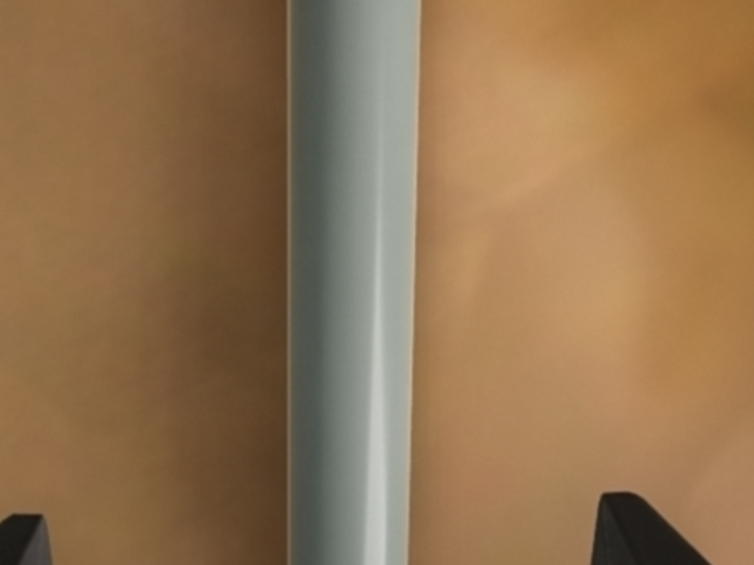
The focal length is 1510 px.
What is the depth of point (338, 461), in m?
0.157
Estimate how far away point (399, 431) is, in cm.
15.9
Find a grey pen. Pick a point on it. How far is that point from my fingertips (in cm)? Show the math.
Where the fingertips would meet: pixel (320, 562), depth ≈ 12.5 cm
Grey pen: pixel (371, 108), depth ≈ 14.9 cm
Ahead = object depth - fingertip depth = 14.9 - 12.5 = 2.4 cm
Right of the fingertips ≈ 0.5 cm
Down from the fingertips ≈ -4.0 cm
Total distance = √(ahead² + right² + down²) = √(2.4² + 0.5² + (-4.0)²) = 4.7 cm
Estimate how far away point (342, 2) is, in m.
0.147
